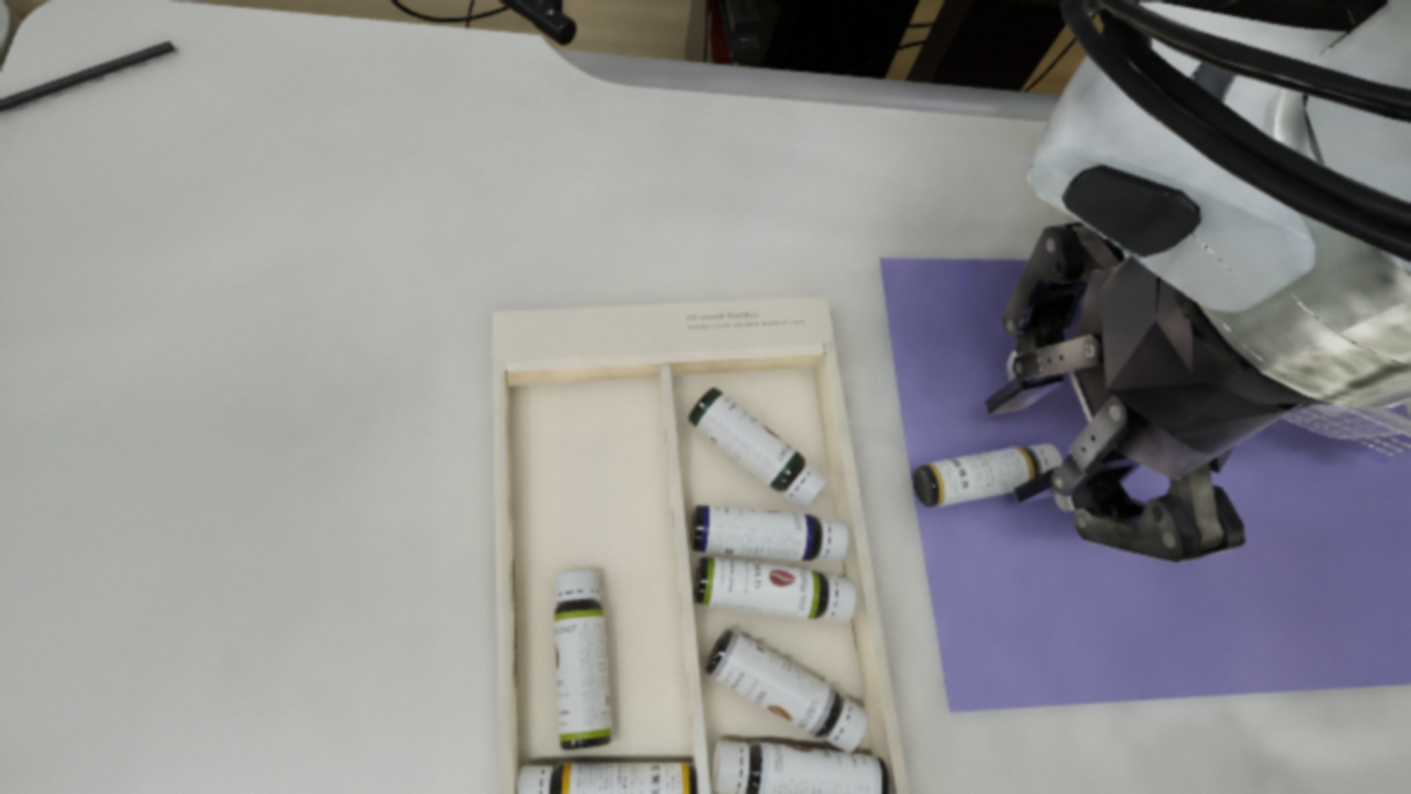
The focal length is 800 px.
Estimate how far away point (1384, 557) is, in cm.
46.1
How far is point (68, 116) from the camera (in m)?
0.463
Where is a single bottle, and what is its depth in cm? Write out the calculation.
Position in the image: (930, 478)
Edges: (915, 488), (1037, 464)
Apparent span = √((1037 - 915)² + (488 - 464)²) = 124 px
Real span ≈ 6.6 cm
Depth = focal length · real span / apparent span = 800 · 6.6 / 124 = 42.6 cm
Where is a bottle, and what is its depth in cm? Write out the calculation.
Position in the image: (574, 655)
Edges: (579, 599), (585, 747)
Apparent span = √((585 - 579)² + (747 - 599)²) = 148 px
Real span ≈ 6.4 cm
Depth = focal length · real span / apparent span = 800 · 6.4 / 148 = 34.6 cm
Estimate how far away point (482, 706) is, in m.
0.379
